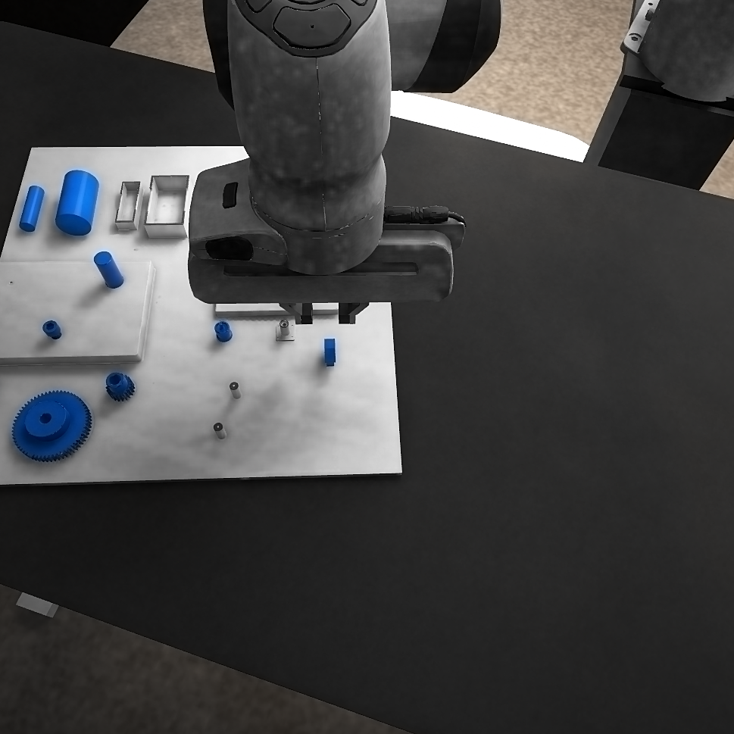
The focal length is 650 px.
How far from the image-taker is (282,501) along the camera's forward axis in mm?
542

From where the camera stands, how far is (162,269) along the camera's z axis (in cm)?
64.2

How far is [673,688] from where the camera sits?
0.484 m

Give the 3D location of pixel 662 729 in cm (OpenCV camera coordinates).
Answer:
(21.4, 26.3, 47.1)

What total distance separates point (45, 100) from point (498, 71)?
154.5cm

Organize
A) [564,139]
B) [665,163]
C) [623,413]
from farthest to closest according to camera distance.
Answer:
[564,139] > [665,163] > [623,413]

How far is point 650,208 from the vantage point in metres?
0.704

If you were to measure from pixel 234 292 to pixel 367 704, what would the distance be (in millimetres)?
320

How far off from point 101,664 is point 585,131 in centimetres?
177.4

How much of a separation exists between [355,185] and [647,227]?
44.0 centimetres

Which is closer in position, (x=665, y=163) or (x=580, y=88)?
(x=665, y=163)

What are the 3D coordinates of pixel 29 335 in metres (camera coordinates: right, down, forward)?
(-0.304, -0.029, 0.587)

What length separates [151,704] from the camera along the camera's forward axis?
1.149 meters

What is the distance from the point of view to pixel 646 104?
798mm

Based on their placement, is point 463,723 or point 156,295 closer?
point 463,723

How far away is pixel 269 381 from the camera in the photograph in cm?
58.7

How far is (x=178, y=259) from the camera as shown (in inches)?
25.50
